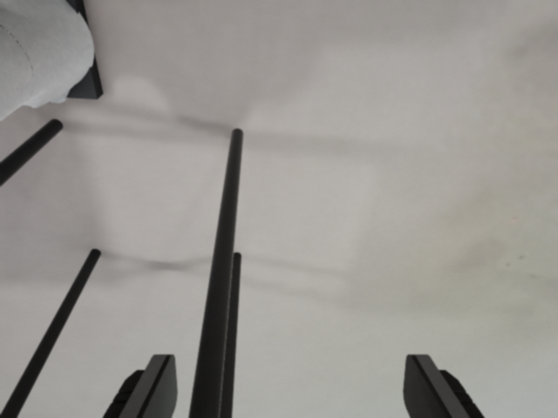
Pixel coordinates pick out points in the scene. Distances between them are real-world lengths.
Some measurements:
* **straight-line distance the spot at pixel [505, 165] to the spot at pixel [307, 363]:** 77 centimeters
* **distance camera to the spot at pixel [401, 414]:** 133 centimeters
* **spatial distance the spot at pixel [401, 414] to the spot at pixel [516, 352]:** 48 centimeters
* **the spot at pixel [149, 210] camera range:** 73 centimeters
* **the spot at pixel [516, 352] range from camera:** 111 centimeters
